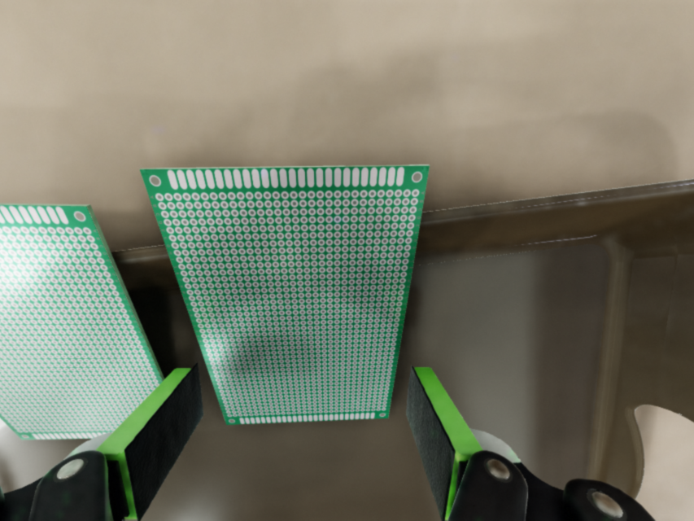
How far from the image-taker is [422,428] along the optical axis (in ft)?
0.30

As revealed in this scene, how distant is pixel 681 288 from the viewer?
0.11 m

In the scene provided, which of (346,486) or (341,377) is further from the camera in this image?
(346,486)

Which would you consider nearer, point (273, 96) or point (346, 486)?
point (273, 96)

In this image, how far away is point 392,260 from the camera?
0.09 metres

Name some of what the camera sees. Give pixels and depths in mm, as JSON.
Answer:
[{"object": "green pcb", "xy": [278, 242], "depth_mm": 82}]

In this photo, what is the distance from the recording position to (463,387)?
0.13 meters

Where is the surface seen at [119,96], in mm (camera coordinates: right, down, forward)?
(-92, -66, 98)

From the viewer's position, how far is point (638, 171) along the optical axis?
12.0cm

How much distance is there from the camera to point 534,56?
0.11 metres

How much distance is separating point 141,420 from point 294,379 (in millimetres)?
55

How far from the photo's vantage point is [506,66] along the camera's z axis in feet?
0.35

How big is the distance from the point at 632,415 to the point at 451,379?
0.09m

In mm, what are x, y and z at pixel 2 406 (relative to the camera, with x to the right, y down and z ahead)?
(-155, 65, 106)

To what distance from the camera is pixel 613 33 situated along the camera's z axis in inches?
4.24

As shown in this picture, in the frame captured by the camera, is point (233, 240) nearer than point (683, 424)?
Yes

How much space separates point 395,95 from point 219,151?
0.07 metres

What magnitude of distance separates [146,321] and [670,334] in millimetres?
228
